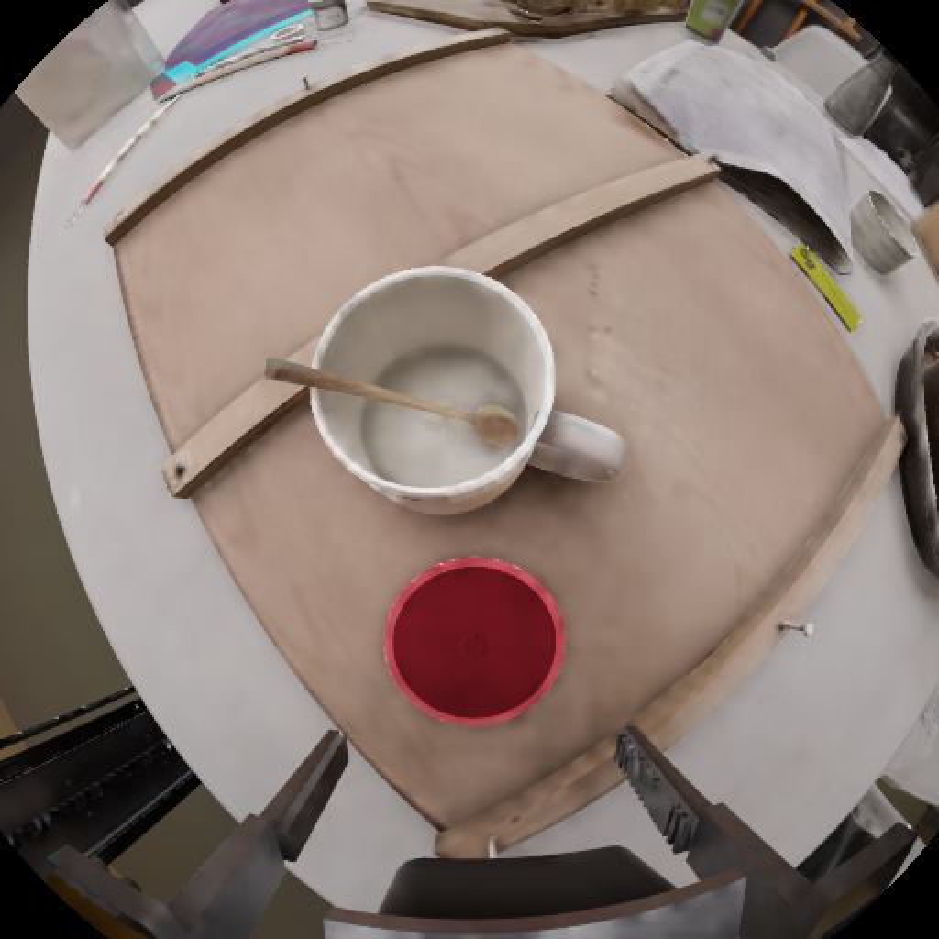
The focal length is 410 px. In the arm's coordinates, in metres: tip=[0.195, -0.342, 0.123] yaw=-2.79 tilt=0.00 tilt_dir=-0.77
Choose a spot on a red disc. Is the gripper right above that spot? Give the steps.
Red disc: pixel (492, 622)
Where the gripper would land: (479, 675)
Error right in the picture ≈ 0.006 m
Error up in the picture ≈ 0.029 m
Picture right, in the arm's axes = (cos(yaw), sin(yaw)) = (cos(-2.79), sin(-2.79)) = (-0.939, -0.344)
Picture up, in the arm's axes = (-sin(yaw), cos(yaw)) = (0.344, -0.939)
Move = error right × picture right + error up × picture up = 0.006 × (-0.939, -0.344) + 0.029 × (0.344, -0.939) = (0.004, -0.029) m
Goal = tip + move = (0.195, -0.342) + (0.004, -0.029) = (0.199, -0.371) m
Length of the move = √(0.004² + (-0.029)²) = 0.029 m
Lined up (within 0.02 m)? 0.029 ≥ 0.02, so no
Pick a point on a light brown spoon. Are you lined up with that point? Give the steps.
Light brown spoon: pixel (490, 422)
Where the gripper would land: (479, 675)
Error right in the picture ≈ 0.004 m
Error up in the picture ≈ 0.125 m
Picture right, in the arm's axes = (cos(yaw), sin(yaw)) = (cos(-2.79), sin(-2.79)) = (-0.939, -0.344)
Picture up, in the arm's axes = (-sin(yaw), cos(yaw)) = (0.344, -0.939)
Move = error right × picture right + error up × picture up = 0.004 × (-0.939, -0.344) + 0.125 × (0.344, -0.939) = (0.039, -0.119) m
Goal = tip + move = (0.195, -0.342) + (0.039, -0.119) = (0.234, -0.461) m
Length of the move = √(0.039² + (-0.119)²) = 0.125 m
Lined up (within 0.02 m)? 0.125 ≥ 0.02, so no
